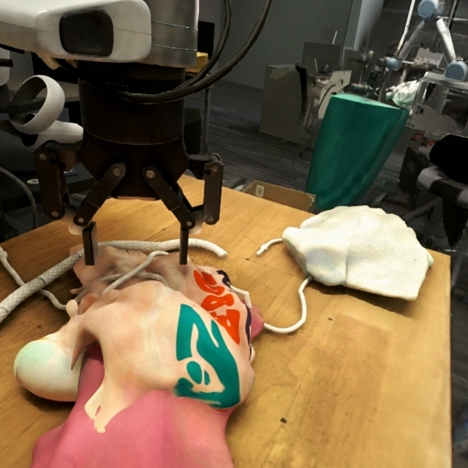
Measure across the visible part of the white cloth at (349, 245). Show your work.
True size: about 24.5 cm
Edges: (282, 233), (433, 261)
Size in pixels = sqrt((433 - 282)^2 + (261 - 233)^2) = 154 px
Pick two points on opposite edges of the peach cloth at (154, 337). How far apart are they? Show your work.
True size: about 18.4 cm
Edges: (99, 432), (198, 265)
Size in pixels = sqrt((198 - 99)^2 + (432 - 265)^2) = 194 px
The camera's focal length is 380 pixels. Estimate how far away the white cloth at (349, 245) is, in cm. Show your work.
Distance = focal length * true size / size in pixels = 380 * 24.5 / 154 = 60.5 cm
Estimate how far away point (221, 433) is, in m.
0.297
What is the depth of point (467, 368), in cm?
168.0
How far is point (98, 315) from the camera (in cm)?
29.9
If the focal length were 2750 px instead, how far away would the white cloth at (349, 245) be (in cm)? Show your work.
Distance = focal length * true size / size in pixels = 2750 * 24.5 / 154 = 437.5 cm
